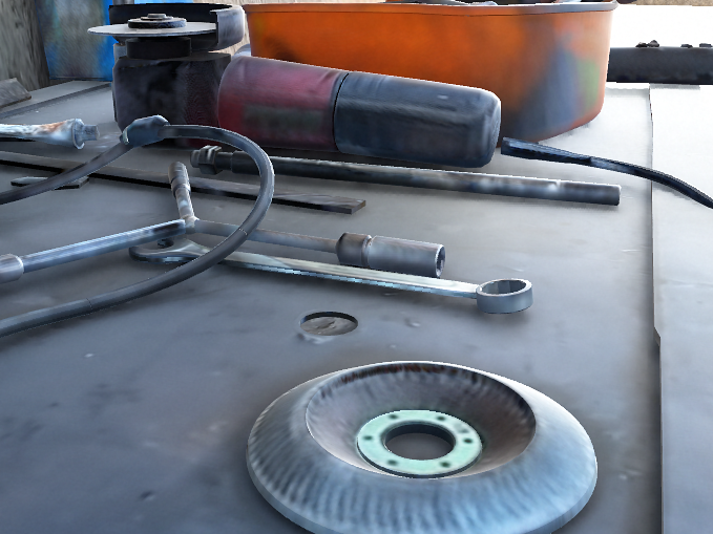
Between the long steel rod at (401, 176) and the dark grey cable at (18, 324), the one lying at greater depth is the long steel rod.
In the real scene, the dark grey cable at (18, 324) and the long steel rod at (401, 176) are separated by 28.1 cm, point to point.
The vector from pixel (479, 235) to pixel (315, 449) has a length of 25.3 cm.
From the viewpoint of this photo, pixel (131, 306) is 39.6 cm away.
